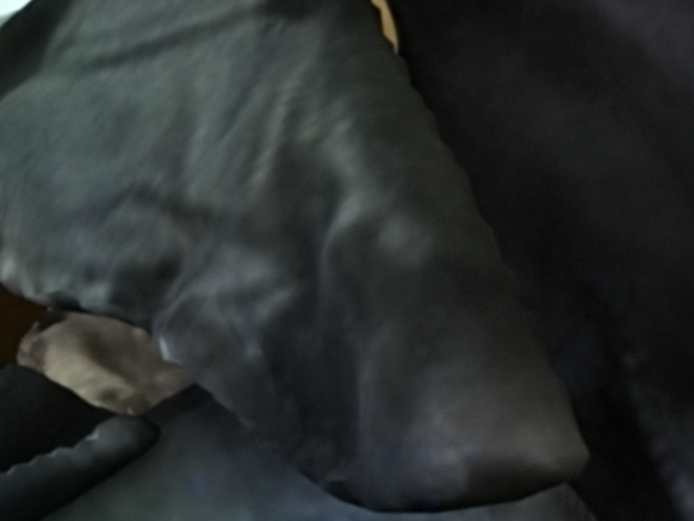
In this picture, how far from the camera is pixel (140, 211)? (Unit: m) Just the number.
0.729
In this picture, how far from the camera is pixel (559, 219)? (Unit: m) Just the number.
0.776
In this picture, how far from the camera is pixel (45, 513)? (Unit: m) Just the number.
0.675
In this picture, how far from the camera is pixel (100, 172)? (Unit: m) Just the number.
0.779
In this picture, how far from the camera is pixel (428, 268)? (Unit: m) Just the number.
0.593
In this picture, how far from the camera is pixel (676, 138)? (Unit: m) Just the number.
0.756
